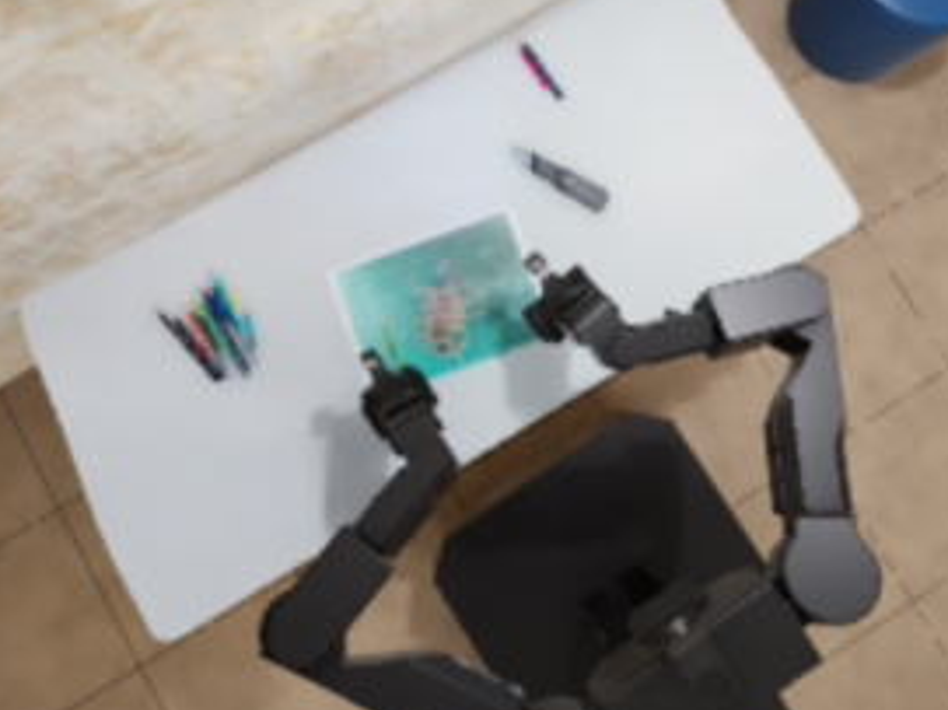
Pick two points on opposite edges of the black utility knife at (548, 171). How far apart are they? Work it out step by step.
Physical span ≈ 17.8 cm
Opposite edges: (511, 151), (605, 203)
Span in pixels = √((605 − 511)² + (203 − 151)²) = 107 px
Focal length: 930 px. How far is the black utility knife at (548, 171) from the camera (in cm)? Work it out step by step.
Depth = focal length × physical span / span in pixels = 930 × 17.8 / 107 = 154.7 cm
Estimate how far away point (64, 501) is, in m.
2.153
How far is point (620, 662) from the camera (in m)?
1.188
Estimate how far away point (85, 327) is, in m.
1.492
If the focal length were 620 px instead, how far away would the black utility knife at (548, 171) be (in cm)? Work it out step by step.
Depth = focal length × physical span / span in pixels = 620 × 17.8 / 107 = 103.1 cm
